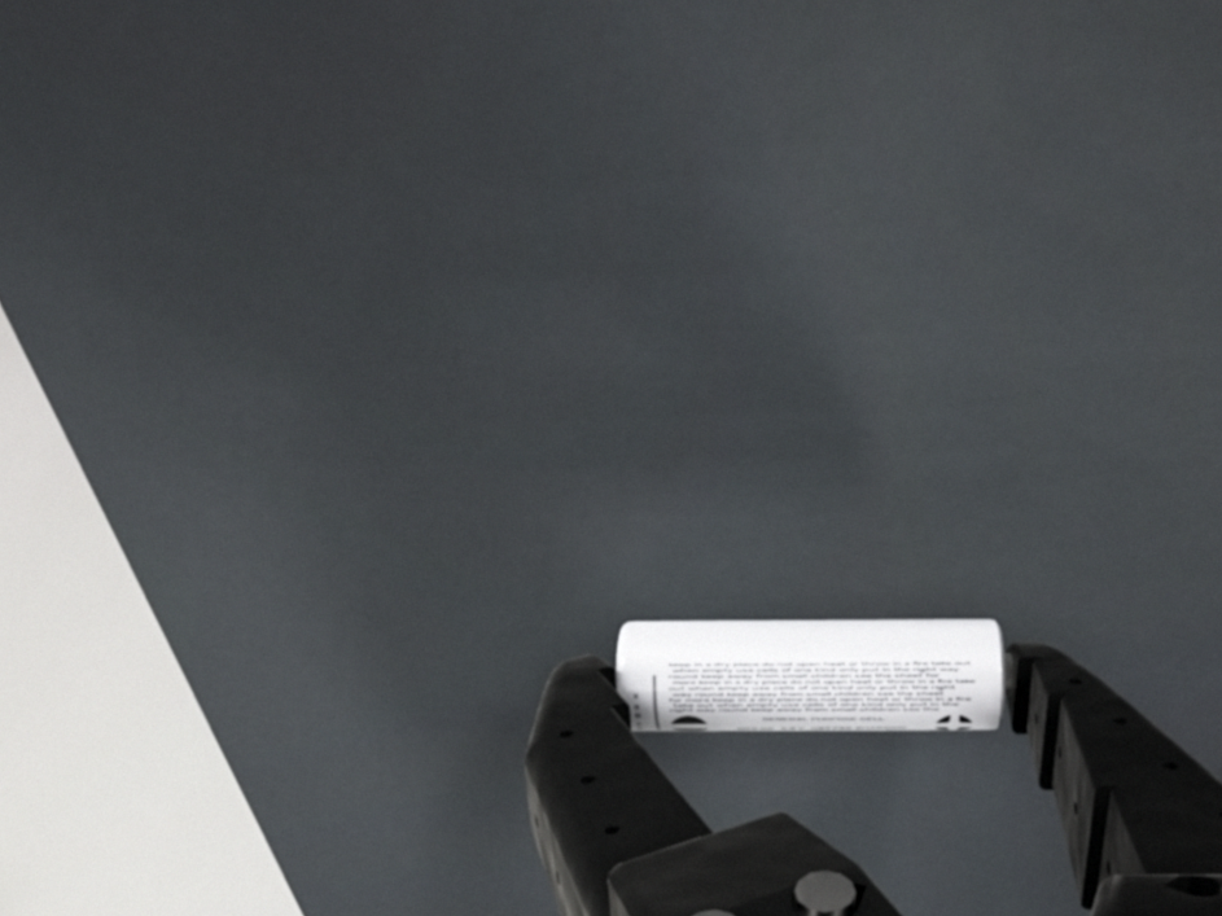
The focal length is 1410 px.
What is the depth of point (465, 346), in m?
0.204
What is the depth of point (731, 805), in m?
0.242
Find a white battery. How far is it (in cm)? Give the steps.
Position in the image: (934, 691)
Opposite edges: (617, 675), (1013, 675)
Size in pixels = 1013 - 617 = 396 px
Actual size: about 5.0 cm
Distance = focal length * actual size / size in pixels = 1410 * 5.0 / 396 = 17.8 cm
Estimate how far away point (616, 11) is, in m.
0.182
